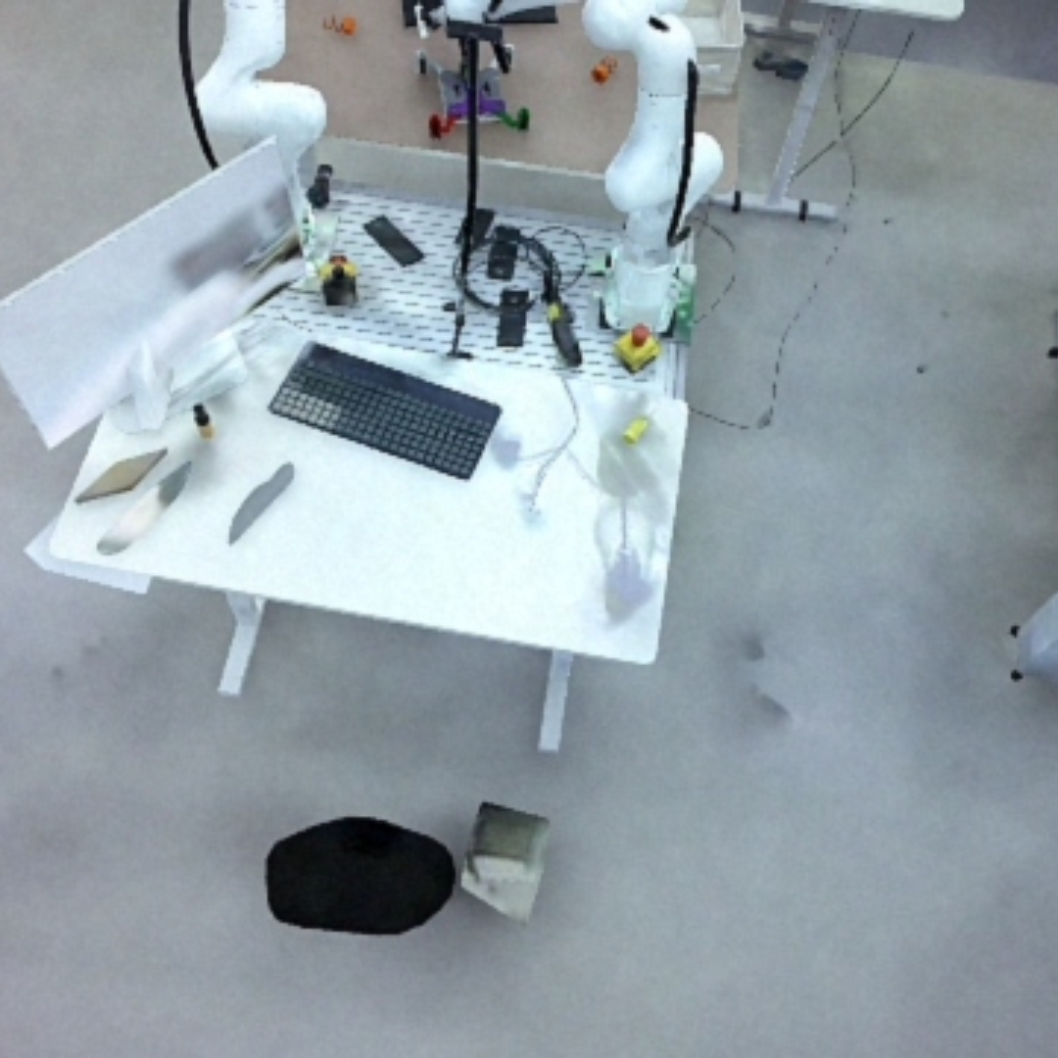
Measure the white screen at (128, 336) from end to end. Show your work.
Actual size ≈ 60.9 cm
Edge pixels: (17, 404), (299, 233)
Size in the image = √((299 - 17)² + (404 - 233)²) = 330 px
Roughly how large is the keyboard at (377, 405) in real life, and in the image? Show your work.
Actual size ≈ 42.2 cm
Edge pixels: (288, 375), (484, 443)
Size in the image = √((484 - 288)² + (443 - 375)²) = 207 px
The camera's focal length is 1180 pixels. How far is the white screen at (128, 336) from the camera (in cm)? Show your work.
Distance = focal length · actual size / size in the image = 1180 · 60.9 / 330 = 217.8 cm
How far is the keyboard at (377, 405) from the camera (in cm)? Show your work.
Distance = focal length · actual size / size in the image = 1180 · 42.2 / 207 = 240.6 cm
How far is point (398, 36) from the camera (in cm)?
280.7
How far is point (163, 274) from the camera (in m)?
2.08
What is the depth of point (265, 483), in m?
2.25
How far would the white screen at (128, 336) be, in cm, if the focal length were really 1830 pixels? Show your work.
Distance = focal length · actual size / size in the image = 1830 · 60.9 / 330 = 337.7 cm
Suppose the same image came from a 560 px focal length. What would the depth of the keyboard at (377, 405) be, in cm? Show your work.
Distance = focal length · actual size / size in the image = 560 · 42.2 / 207 = 114.2 cm
